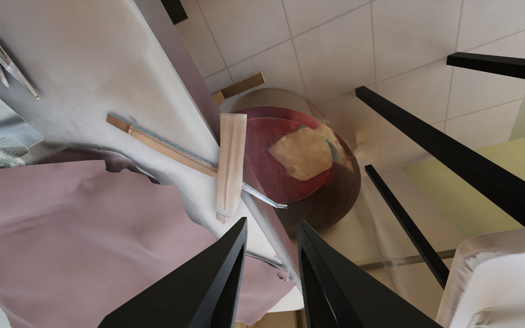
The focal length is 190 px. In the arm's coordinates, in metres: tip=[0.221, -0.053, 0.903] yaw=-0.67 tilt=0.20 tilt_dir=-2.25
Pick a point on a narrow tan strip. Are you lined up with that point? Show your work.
Narrow tan strip: pixel (171, 153)
Spot straight below the gripper: (274, 59)
Gap right in the picture ≈ -0.084 m
Gap up in the picture ≈ 0.014 m, after correcting for the viewing angle (in raw pixels, the point is below the landing spot)
Picture right, in the arm's axes = (cos(yaw), sin(yaw)) = (cos(-0.67), sin(-0.67)) = (0.784, -0.621)
Picture up, in the arm's axes = (-sin(yaw), cos(yaw)) = (0.621, 0.784)
Move = gap right * picture right + gap up * picture up = -0.084 * (0.784, -0.621) + 0.014 * (0.621, 0.784) = (-0.057, 0.063) m
Goal = tip + move = (0.221, -0.053) + (-0.057, 0.063) = (0.164, 0.010) m
Length of the move = sqrt((-0.057)^2 + 0.063^2) = 0.085 m
Lined up (within 0.02 m)? 0.085 >= 0.02, so no
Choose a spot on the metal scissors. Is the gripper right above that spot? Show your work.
Metal scissors: pixel (11, 68)
Spot straight below the gripper: (274, 59)
Gap right in the picture ≈ -0.169 m
Gap up in the picture ≈ 0.077 m, after correcting for the viewing angle (in raw pixels, the point is below the landing spot)
Picture right, in the arm's axes = (cos(yaw), sin(yaw)) = (cos(-0.67), sin(-0.67)) = (0.784, -0.621)
Picture up, in the arm's axes = (-sin(yaw), cos(yaw)) = (0.621, 0.784)
Move = gap right * picture right + gap up * picture up = -0.169 * (0.784, -0.621) + 0.077 * (0.621, 0.784) = (-0.085, 0.165) m
Goal = tip + move = (0.221, -0.053) + (-0.085, 0.165) = (0.136, 0.112) m
Length of the move = sqrt((-0.085)^2 + 0.165^2) = 0.186 m
Lined up (within 0.02 m)? 0.186 >= 0.02, so no
